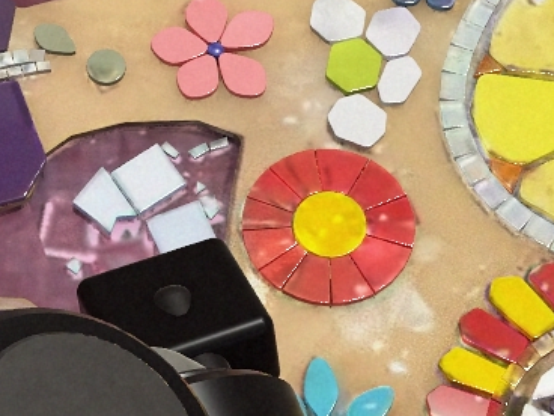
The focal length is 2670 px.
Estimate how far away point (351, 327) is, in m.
0.903
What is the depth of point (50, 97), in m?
0.940
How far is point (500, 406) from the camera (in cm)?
88.9
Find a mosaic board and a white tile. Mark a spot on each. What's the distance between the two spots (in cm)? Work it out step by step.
Mosaic board: pixel (483, 253), depth ≈ 92.1 cm
White tile: pixel (101, 202), depth ≈ 92.0 cm
Offset in the image plane ≈ 13.3 cm
Depth offset = 92.1 - 92.0 = 0.1 cm
Distance = √(offset in the image plane² + depth offset²) = √(13.3² + 0.1²) = 13.3 cm
